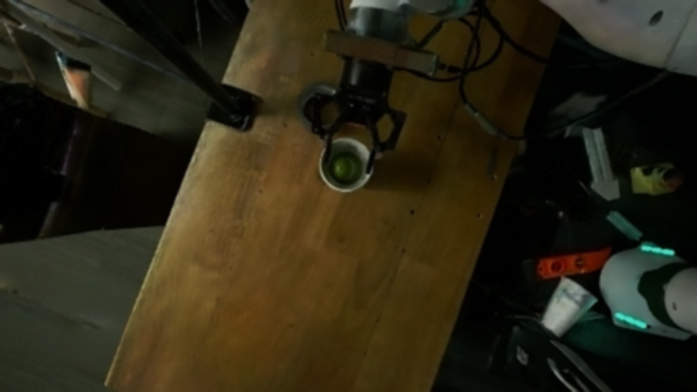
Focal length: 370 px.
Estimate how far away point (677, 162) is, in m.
0.829
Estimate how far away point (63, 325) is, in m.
1.556
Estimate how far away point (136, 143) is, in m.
1.227
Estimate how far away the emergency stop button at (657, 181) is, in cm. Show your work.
Actual size ~ 6.6 cm
Edges: (657, 163), (657, 194)
Size in the image = 194 - 163 = 31 px
Distance from the camera = focal length * actual size / size in the image = 370 * 6.6 / 31 = 78.8 cm
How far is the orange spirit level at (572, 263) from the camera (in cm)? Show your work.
Actual size ~ 16.0 cm
Edges: (535, 270), (608, 257)
Size in the image = sqrt((608 - 535)**2 + (270 - 257)**2) = 74 px
Distance from the camera = focal length * actual size / size in the image = 370 * 16.0 / 74 = 80.0 cm
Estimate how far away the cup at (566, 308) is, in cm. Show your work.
Actual size ~ 10.9 cm
Edges: (551, 331), (581, 286)
Size in the image = sqrt((581 - 551)**2 + (331 - 286)**2) = 54 px
Distance from the camera = focal length * actual size / size in the image = 370 * 10.9 / 54 = 74.7 cm
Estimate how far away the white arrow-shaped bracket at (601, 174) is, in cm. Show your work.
Actual size ~ 15.9 cm
Edges: (591, 130), (608, 199)
Size in the image = sqrt((608 - 591)**2 + (199 - 130)**2) = 71 px
Distance from the camera = focal length * actual size / size in the image = 370 * 15.9 / 71 = 82.9 cm
